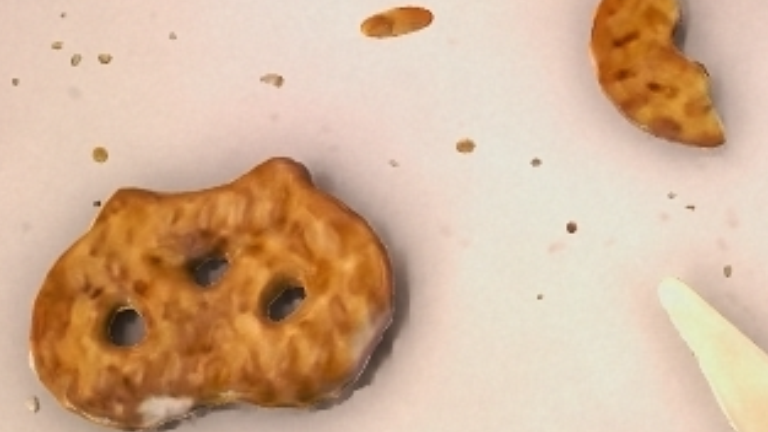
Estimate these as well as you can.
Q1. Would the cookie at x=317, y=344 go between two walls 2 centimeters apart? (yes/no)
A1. No

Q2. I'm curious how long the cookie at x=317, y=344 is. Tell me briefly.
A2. Best guess, 6.0 centimeters.

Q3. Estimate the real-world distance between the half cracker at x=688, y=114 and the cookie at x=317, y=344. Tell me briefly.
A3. Estimated: 7.4 centimeters.

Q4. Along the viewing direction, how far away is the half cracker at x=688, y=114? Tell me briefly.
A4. 24.0 centimeters or so.

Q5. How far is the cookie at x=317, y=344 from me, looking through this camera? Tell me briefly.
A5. Approximately 23.1 centimeters.

